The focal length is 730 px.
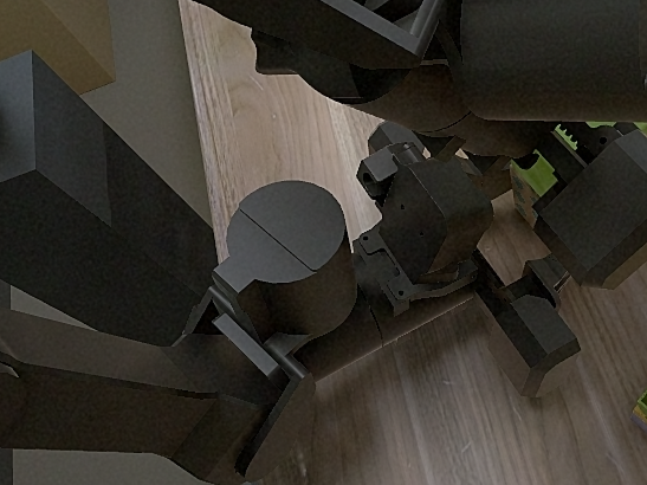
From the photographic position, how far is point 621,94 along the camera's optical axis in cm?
19.6

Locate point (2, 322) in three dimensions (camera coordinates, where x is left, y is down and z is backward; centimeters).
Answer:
(11.2, 2.8, -26.4)

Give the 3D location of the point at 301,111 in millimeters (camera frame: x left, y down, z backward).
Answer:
(17, -104, -579)

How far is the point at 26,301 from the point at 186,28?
3.966 ft

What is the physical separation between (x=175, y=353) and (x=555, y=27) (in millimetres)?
243

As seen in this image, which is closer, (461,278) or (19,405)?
(19,405)

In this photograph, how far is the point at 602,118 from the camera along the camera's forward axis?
0.698ft

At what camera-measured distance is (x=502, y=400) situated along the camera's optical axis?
446mm

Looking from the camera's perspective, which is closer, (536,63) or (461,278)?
(536,63)

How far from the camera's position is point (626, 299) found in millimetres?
448

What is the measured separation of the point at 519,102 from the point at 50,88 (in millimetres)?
599

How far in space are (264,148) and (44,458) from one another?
118.0 cm

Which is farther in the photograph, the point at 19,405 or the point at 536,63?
the point at 19,405

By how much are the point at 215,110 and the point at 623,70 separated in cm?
45.2

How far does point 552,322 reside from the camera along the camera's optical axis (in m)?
0.382

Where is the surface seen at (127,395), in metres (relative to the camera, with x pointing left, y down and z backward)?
(0.078, 0.061, -0.298)

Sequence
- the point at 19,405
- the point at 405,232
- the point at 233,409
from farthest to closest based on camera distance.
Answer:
the point at 405,232 > the point at 233,409 > the point at 19,405

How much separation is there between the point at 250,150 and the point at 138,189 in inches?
12.05

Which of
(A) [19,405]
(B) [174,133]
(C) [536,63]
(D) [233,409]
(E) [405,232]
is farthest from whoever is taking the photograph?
(B) [174,133]

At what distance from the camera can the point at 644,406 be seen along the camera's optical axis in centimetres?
37.6

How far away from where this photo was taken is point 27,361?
9.88 inches

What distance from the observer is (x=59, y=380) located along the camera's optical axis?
263 millimetres

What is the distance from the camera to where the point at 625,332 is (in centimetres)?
44.0
